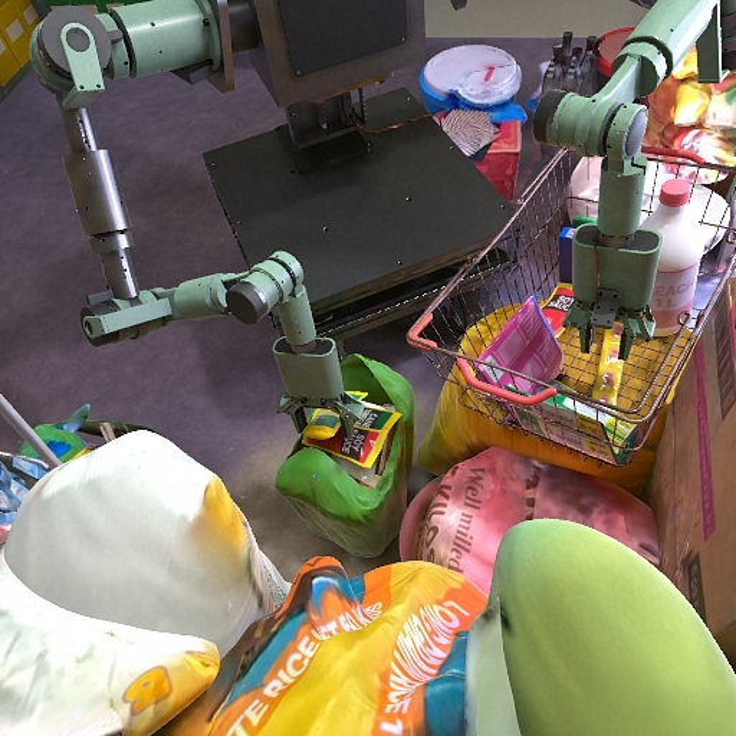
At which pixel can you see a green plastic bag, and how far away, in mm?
(365, 515), 1074 mm

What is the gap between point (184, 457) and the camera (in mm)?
601

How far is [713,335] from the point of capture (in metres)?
0.76

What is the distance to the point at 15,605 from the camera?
55.2 centimetres

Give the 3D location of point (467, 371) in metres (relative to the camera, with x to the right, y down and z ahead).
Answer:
(0.119, 0.004, 0.774)

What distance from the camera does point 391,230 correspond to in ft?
4.29

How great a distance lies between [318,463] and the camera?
3.569ft

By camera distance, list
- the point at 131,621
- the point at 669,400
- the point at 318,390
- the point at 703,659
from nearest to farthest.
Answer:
1. the point at 703,659
2. the point at 131,621
3. the point at 669,400
4. the point at 318,390

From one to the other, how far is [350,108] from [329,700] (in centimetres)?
122.0

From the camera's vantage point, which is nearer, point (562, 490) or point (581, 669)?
point (581, 669)

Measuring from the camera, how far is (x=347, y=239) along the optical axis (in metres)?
1.31

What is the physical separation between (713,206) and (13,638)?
1.51m

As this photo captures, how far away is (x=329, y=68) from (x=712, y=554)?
893 mm

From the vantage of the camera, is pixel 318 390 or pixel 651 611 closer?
pixel 651 611

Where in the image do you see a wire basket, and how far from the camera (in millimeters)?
[476,385], 764 millimeters

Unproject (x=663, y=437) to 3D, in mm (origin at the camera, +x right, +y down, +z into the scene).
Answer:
(423, 100, 930)

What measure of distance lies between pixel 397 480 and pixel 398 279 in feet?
1.30

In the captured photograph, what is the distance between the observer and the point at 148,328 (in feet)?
3.50

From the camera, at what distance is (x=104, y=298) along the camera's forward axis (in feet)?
3.37
